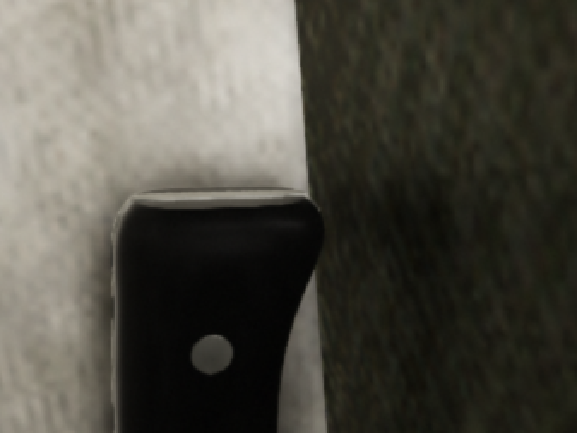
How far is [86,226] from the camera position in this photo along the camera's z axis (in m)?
0.116

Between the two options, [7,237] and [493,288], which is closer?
[493,288]

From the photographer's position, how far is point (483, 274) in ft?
0.299

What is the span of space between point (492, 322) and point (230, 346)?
3.4 cm

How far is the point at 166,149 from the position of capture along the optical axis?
0.116 m

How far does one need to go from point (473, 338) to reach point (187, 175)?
1.87 inches

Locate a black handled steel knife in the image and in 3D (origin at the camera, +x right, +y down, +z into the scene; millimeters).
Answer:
[177,300], at (-14, 11, 103)

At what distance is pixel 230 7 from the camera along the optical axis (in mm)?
114

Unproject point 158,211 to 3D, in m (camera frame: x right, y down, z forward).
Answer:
(-0.016, -0.001, 0.102)

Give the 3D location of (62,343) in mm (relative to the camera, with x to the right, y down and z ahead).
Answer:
(-34, 19, 119)

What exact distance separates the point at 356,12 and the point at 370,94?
1.0 centimetres

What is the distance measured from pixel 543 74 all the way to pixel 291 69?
47 millimetres

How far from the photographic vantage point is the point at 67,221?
0.377ft

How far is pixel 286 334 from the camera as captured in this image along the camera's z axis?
0.110 m

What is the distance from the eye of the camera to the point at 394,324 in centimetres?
10.9

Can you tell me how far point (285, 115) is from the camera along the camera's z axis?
0.391 feet
